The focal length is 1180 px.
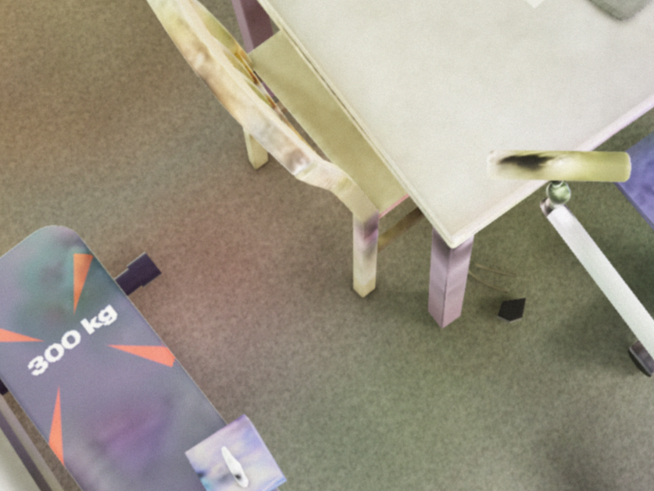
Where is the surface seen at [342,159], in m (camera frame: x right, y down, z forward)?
(0.029, -0.157, 2.150)

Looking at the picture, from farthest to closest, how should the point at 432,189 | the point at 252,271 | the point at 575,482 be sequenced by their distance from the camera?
the point at 252,271 > the point at 575,482 > the point at 432,189

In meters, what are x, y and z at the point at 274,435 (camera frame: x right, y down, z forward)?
(-0.109, 0.397, 2.470)

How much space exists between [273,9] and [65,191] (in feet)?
3.081

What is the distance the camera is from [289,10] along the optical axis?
1908mm

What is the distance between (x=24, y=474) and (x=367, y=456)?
2.254 feet

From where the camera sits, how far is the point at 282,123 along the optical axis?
177.7 cm

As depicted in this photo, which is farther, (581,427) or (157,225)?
(157,225)

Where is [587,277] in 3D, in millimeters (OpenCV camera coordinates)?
(559, 68, 2521)

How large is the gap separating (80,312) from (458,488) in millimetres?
854

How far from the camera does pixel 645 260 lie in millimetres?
2522

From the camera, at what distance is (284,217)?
2607 mm

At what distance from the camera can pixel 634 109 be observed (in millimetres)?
1818

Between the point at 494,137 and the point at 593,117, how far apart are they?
0.512 feet

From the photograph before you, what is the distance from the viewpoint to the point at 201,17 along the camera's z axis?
195.3cm

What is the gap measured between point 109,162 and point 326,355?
2.183 ft

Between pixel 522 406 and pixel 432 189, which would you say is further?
pixel 522 406

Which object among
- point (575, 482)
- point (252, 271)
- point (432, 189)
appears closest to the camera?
point (432, 189)

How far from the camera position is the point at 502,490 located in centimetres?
240.4

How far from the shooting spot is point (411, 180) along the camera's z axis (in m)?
1.810

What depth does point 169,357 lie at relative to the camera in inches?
82.70

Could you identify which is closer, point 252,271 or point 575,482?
point 575,482

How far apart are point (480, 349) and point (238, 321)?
522mm
